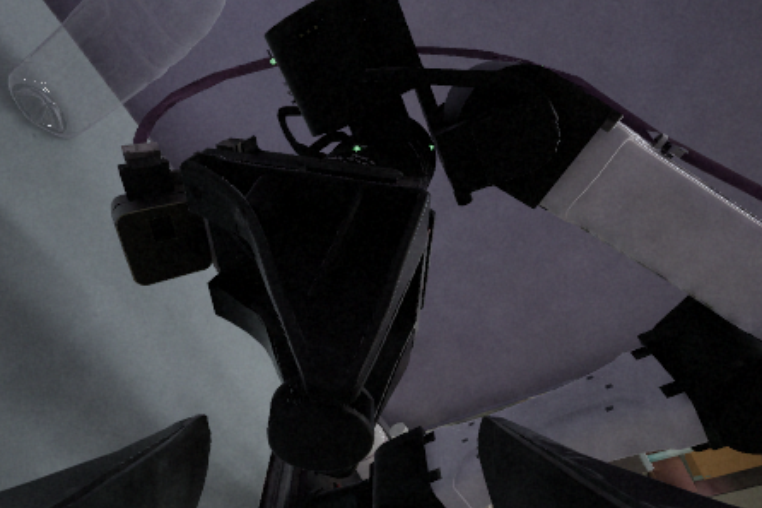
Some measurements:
Query: Along the gripper's pointing direction, would the clear bottle near (151, 16) lie beyond a 0.6 meters advance?
Result: No.
Query: What lateral correction lines the TCP up with pixel (564, 173)? Answer in meters. Use signs: + is right.
Result: 0.12
Query: How far is it, along the gripper's heading, from the fingertips to pixel (564, 173)? Answer in meters.
Result: 0.15
Query: Relative to the gripper, how far over to the left or right is the clear bottle near (151, 16)? Answer in meters. Count right as positive.
Result: -0.13
Query: If the hand keeps moving straight where it points, how far until the fingertips are level with pixel (521, 187)? Answer in meters.
Result: 0.15
Query: left/right distance from the fingertips to pixel (407, 228)
Answer in meters. Use signs: + is right.
Result: 0.02
